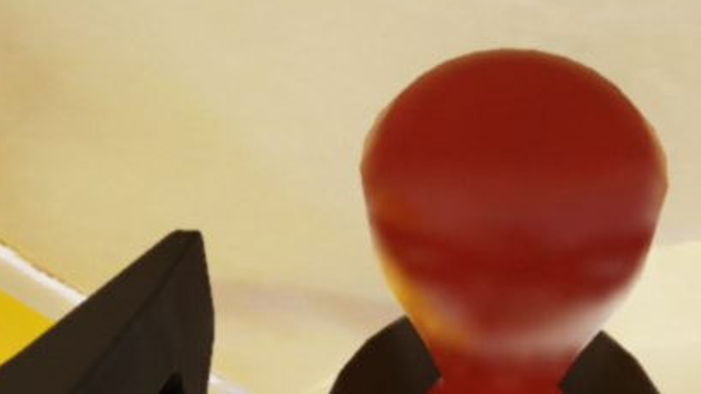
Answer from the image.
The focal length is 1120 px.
Question: how far forward must the claw go to be level with point (x=28, y=189)
(A) 4.2cm (B) 0.9cm (C) 0.4cm (D) 1.9cm
Answer: D

Question: Does the end effector need a leftward or rightward shift to align with point (x=103, y=64)?
(A) right (B) left
Answer: B

Question: Is point (x=335, y=268) to your left, gripper-wise?
(A) No (B) Yes
Answer: B

Question: Point (x=28, y=189) sideways from the fingers: how far?
(A) right 5.5cm (B) left 5.5cm
Answer: B

Question: How far forward of the tool tip is point (x=103, y=64), along the tool axis?
Answer: 0.9cm.

